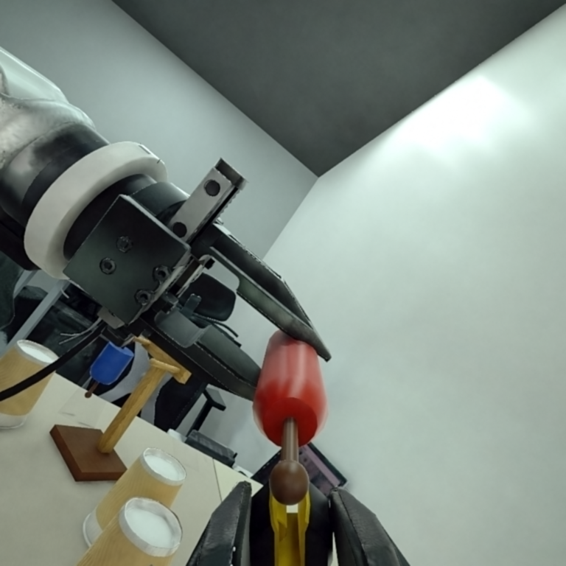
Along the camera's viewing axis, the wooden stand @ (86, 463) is 40.7 cm out.
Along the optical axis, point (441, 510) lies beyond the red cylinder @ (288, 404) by 56.1 cm.
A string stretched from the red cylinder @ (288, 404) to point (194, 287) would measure 144.6 cm.
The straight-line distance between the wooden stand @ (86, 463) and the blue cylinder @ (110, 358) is 12.3 cm.
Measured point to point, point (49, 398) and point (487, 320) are 91.5 cm apart.
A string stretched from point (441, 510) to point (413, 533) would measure 7.8 cm.
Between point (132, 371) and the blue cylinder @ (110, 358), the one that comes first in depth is the blue cylinder @ (110, 358).
